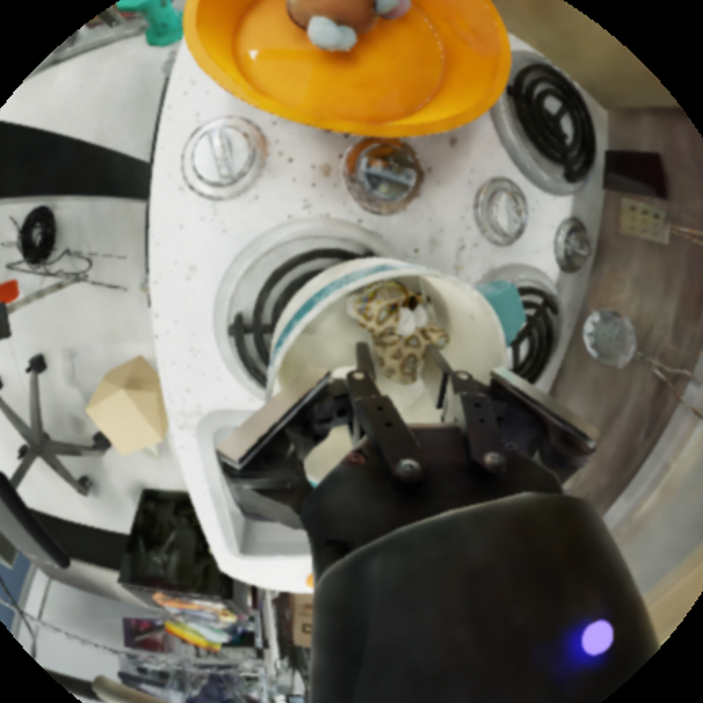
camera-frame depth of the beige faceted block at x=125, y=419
58.2 centimeters
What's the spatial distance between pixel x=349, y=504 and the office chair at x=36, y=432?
121.9 centimeters
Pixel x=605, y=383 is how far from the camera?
20.8 centimeters
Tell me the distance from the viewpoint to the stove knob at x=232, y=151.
12.5 centimeters
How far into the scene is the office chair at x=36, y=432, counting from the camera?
56.4 centimeters
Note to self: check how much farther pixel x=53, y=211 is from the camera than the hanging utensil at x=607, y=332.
28.6 centimeters
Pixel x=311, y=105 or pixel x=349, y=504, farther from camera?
pixel x=311, y=105
